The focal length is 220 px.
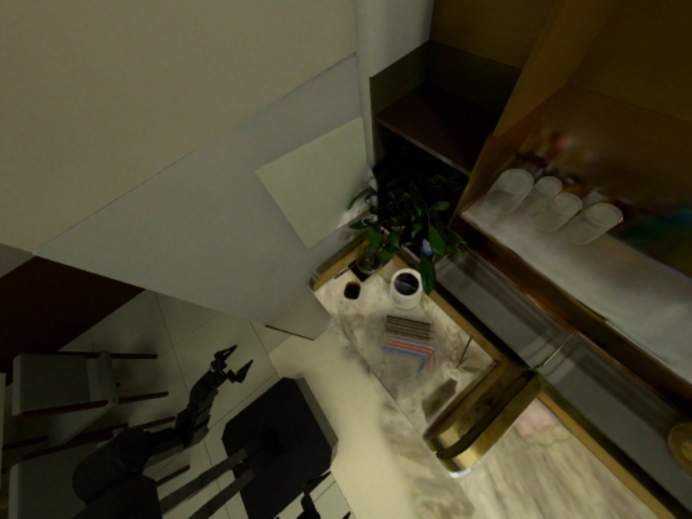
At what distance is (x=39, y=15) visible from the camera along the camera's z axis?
9.75 inches

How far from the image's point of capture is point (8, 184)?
31.4 cm

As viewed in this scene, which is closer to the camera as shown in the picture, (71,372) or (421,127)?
(421,127)

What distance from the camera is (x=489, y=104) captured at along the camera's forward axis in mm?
515

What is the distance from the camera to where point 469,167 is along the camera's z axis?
0.46 meters

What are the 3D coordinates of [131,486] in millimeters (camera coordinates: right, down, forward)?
(-571, 602, 582)

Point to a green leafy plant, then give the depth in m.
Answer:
(409, 210), 0.682 m

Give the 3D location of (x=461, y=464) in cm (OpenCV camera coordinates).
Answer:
(36.5, 64.9, 69.4)

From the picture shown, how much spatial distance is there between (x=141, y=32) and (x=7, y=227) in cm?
36.2

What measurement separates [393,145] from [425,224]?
0.910ft

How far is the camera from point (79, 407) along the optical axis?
1.35 meters

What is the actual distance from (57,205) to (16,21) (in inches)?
9.39

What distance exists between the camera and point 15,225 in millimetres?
346

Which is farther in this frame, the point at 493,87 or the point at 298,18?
the point at 493,87

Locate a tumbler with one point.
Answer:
(506, 185)

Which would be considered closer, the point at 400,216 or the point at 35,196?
the point at 35,196

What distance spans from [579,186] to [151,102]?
830mm

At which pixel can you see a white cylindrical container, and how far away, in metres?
(410, 278), 0.990 metres

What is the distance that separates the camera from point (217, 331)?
2.08 metres

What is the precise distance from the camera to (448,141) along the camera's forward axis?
50.2cm
